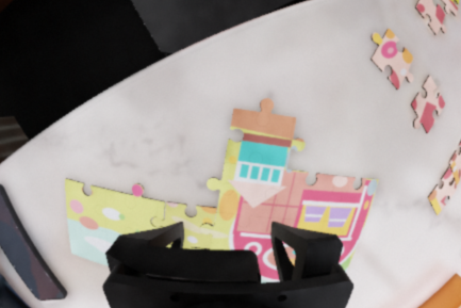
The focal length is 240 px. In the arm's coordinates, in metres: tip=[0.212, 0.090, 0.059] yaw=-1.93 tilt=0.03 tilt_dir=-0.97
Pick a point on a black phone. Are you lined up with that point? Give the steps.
Black phone: at (9, 230)
Spot straight below the gripper: (226, 214)
Offset right in the picture ≈ -0.289 m
Offset up in the picture ≈ -0.059 m
Picture right, in the arm's axes = (cos(yaw), sin(yaw)) = (cos(-1.93), sin(-1.93)) = (-0.352, -0.936)
Picture up, in the arm's axes = (-sin(yaw), cos(yaw)) = (0.936, -0.352)
Move = offset right × picture right + offset up × picture up = -0.289 × (-0.352, -0.936) + (-0.059) × (0.936, -0.352) = (0.047, 0.291) m
Goal = tip + move = (0.212, 0.090) + (0.047, 0.291) = (0.259, 0.381) m
Length of the move = √(0.047² + 0.291²) = 0.295 m
Lined up (within 0.02 m)? 0.295 ≥ 0.02, so no
